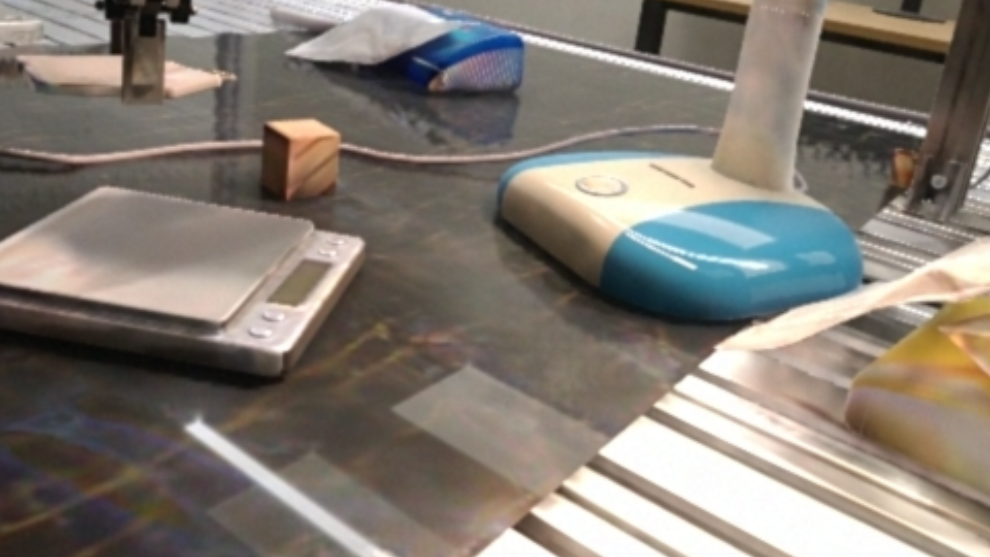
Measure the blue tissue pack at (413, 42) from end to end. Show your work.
Physical size ≈ 17.7 cm
Edges: (340, 24), (523, 71)
Size in the image = √((523 - 340)² + (71 - 24)²) = 189 px
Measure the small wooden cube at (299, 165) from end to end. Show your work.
Physical size ≈ 4.4 cm
Edges: (297, 199), (302, 119)
Size in the image = √((302 - 297)² + (199 - 119)²) = 80 px
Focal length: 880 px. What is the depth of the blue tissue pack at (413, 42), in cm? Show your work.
Distance from the camera = focal length × physical size / size in the image = 880 × 17.7 / 189 = 82.4 cm
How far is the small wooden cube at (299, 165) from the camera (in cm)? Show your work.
Distance from the camera = focal length × physical size / size in the image = 880 × 4.4 / 80 = 48.4 cm
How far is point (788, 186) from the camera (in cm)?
47.3
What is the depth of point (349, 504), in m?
0.243
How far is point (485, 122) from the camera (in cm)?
66.4
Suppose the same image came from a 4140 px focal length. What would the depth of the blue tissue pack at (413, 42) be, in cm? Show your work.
Distance from the camera = focal length × physical size / size in the image = 4140 × 17.7 / 189 = 387.7 cm
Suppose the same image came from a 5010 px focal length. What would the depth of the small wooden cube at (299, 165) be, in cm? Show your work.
Distance from the camera = focal length × physical size / size in the image = 5010 × 4.4 / 80 = 275.6 cm
